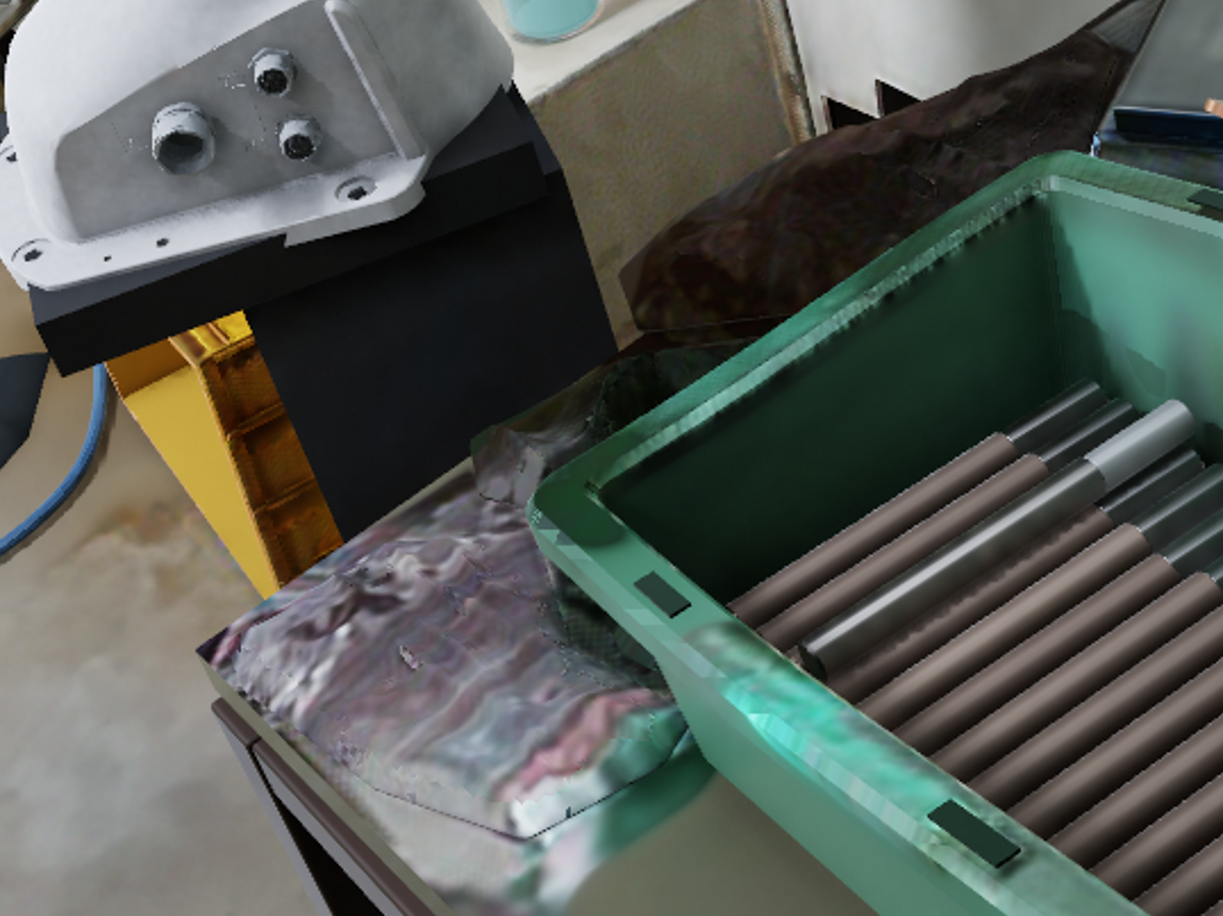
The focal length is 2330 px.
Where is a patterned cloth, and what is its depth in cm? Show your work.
Position in the image: (455, 712)
Endpoints: (356, 776), (559, 609)
Apparent size = √((559 - 356)² + (776 - 609)²) = 263 px
True size ≈ 8.3 cm
Depth = focal length · true size / apparent size = 2330 · 8.3 / 263 = 73.5 cm
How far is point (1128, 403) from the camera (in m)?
0.663
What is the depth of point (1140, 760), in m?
0.568
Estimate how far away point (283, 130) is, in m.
0.895
